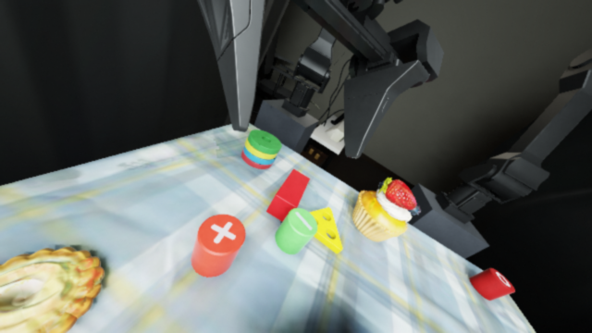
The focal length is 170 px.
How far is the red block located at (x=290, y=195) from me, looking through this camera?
168 millimetres.
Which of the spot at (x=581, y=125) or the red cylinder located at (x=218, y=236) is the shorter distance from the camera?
The red cylinder located at (x=218, y=236).
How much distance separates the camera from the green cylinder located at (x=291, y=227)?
134 millimetres.
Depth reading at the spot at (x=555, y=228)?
522 millimetres.
